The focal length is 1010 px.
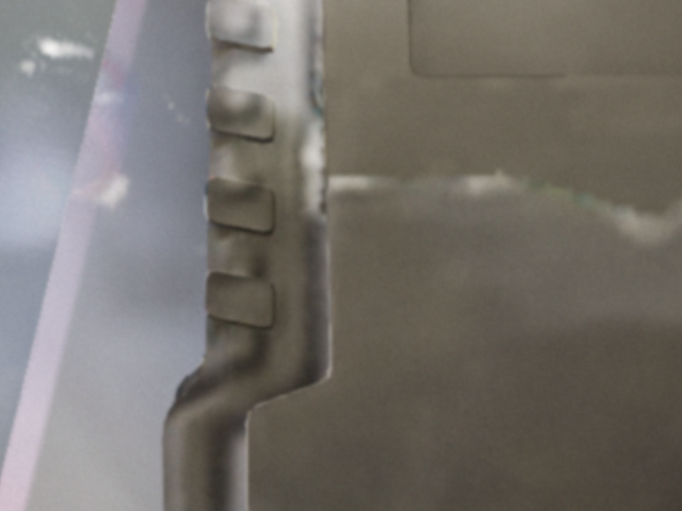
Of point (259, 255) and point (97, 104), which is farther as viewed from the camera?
point (97, 104)

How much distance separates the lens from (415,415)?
10.7cm

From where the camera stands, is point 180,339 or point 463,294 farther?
point 180,339

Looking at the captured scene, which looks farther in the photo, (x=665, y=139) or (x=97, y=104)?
(x=97, y=104)

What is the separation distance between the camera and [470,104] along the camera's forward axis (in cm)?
11.1

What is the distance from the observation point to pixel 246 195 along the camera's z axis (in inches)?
4.36

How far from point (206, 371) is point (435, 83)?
4.1 centimetres

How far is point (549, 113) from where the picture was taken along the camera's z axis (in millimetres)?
112

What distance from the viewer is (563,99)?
0.112 meters

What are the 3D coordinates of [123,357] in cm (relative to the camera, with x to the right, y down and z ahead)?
(-3.7, 1.7, 17.0)

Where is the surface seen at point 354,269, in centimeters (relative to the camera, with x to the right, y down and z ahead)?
(0.1, 0.2, 10.9)

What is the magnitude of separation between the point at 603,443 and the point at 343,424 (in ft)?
0.090

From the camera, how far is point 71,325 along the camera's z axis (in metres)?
0.171

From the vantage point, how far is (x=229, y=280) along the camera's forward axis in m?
0.110

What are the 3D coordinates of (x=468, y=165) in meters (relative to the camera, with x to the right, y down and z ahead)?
(0.014, -0.010, 0.111)

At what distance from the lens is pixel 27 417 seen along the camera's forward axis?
169 mm

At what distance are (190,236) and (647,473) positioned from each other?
0.092 m

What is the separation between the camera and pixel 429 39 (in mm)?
113

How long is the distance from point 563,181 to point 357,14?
0.029 m
